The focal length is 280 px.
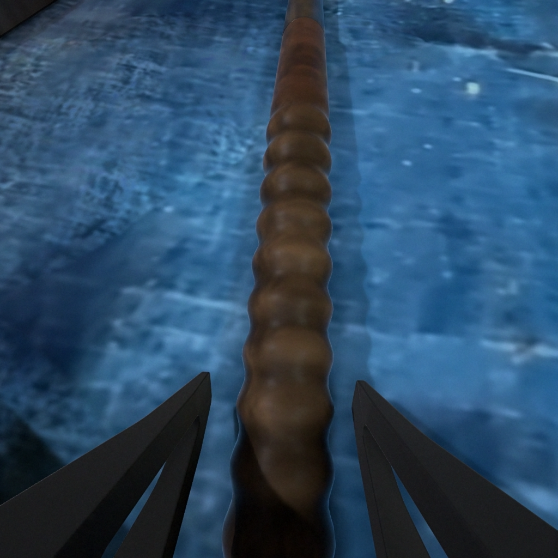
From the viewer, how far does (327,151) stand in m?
0.128

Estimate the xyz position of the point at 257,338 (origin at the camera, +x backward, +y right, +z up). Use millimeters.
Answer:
(-97, -7, -21)

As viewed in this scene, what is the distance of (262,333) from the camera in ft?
0.317

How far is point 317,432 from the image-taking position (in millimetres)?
87

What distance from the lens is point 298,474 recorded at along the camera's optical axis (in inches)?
3.12

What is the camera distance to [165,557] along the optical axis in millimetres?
72

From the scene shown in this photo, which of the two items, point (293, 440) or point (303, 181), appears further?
point (303, 181)

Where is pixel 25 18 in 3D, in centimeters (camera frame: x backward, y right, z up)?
(-19.5, -17.9, 18.4)

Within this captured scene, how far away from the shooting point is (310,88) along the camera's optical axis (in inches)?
5.31

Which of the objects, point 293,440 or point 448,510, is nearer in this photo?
point 448,510

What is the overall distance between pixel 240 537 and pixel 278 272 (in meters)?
0.080

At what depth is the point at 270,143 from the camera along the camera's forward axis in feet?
0.426

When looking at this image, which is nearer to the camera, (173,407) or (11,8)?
(173,407)

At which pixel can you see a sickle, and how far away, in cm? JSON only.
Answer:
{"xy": [280, 383], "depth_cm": 8.9}

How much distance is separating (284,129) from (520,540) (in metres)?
0.143

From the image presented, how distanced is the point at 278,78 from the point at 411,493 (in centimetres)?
17.8

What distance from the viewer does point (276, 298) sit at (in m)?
0.097
